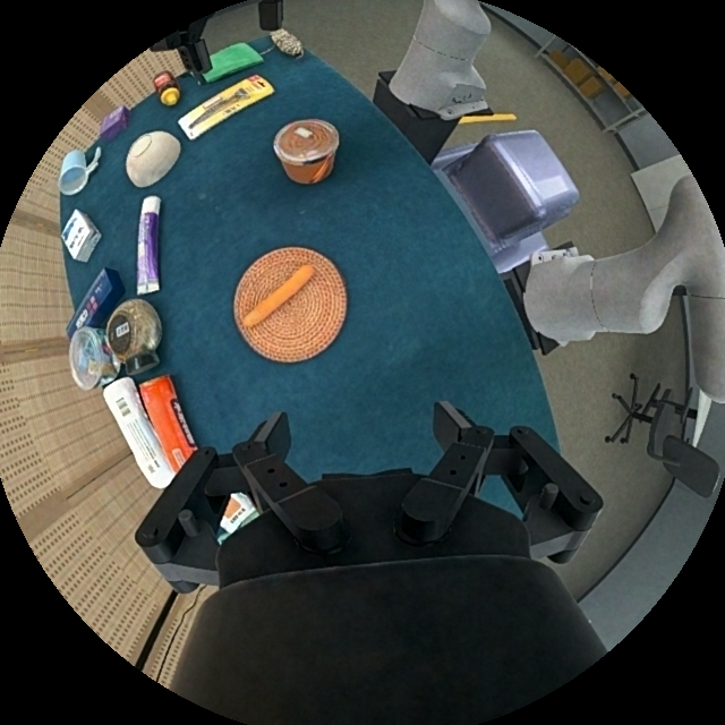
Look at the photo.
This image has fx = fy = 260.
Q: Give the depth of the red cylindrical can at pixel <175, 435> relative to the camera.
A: 305 mm.
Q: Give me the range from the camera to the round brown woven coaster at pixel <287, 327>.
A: 349 mm.
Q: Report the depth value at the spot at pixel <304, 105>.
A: 307 mm.
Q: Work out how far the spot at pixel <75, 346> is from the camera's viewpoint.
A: 254 mm.
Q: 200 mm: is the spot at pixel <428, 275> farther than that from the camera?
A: Yes.
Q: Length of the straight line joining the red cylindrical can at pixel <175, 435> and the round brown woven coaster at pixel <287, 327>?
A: 234 mm.
